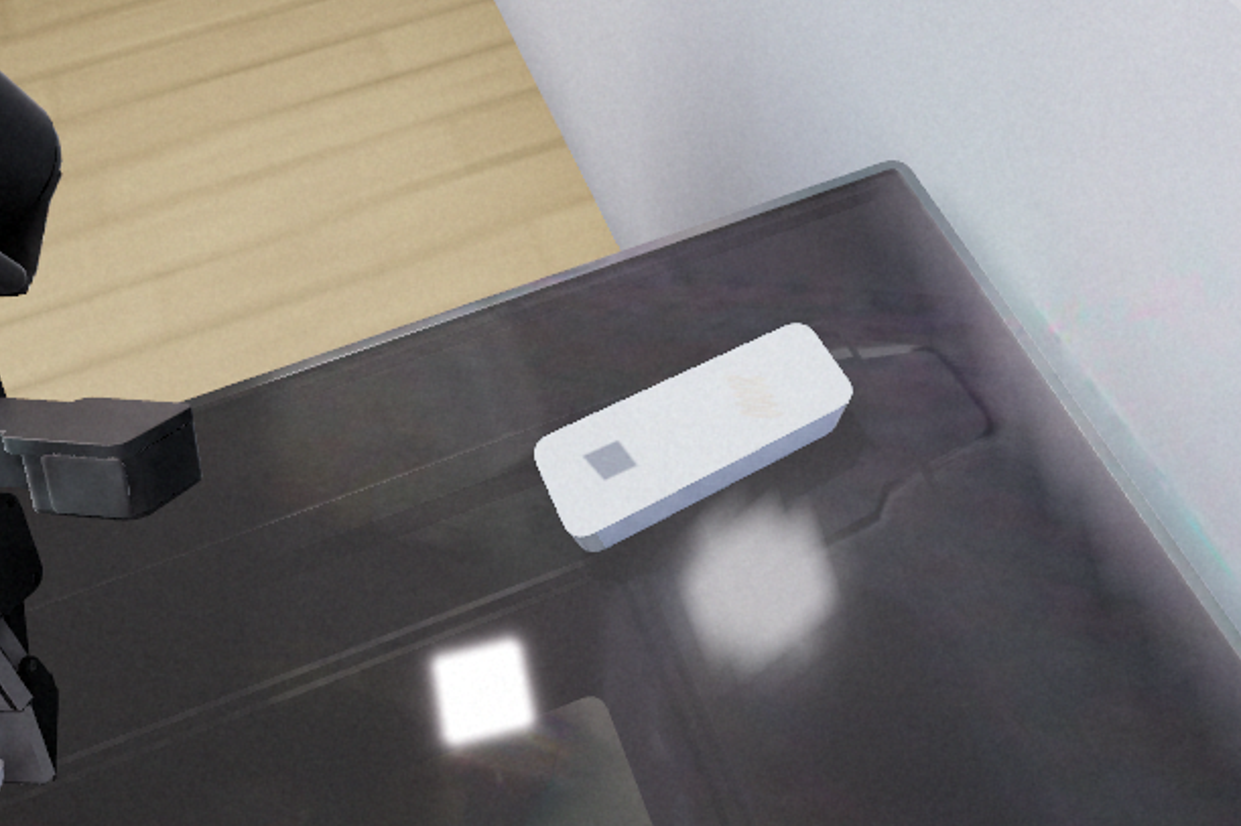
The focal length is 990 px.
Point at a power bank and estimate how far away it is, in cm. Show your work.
Position in the image: (659, 435)
Edge pixels: (554, 502), (834, 362)
Size in pixels = √((834 - 554)² + (502 - 362)²) = 313 px
Real size ≈ 16.8 cm
Distance from the camera = focal length · real size / size in pixels = 990 · 16.8 / 313 = 53.1 cm
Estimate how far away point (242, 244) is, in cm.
176.6
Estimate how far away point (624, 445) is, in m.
0.513
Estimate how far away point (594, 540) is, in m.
0.499
